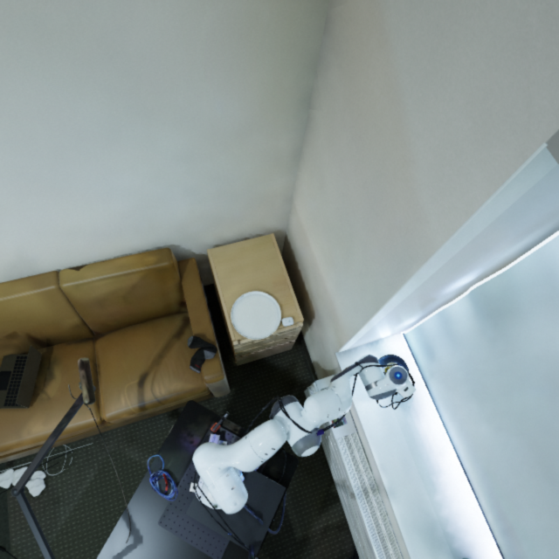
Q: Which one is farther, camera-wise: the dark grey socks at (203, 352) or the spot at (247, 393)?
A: The spot at (247, 393)
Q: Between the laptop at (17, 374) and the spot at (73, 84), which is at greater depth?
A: The laptop at (17, 374)
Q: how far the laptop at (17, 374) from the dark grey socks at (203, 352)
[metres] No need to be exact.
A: 1.0 metres
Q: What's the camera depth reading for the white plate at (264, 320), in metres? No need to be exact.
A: 2.0 metres
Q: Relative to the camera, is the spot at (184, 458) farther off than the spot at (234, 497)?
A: Yes
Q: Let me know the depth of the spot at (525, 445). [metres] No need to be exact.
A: 1.3 metres
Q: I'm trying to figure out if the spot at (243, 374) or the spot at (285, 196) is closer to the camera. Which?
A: The spot at (285, 196)
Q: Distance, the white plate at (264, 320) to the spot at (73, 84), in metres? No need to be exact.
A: 1.3 metres
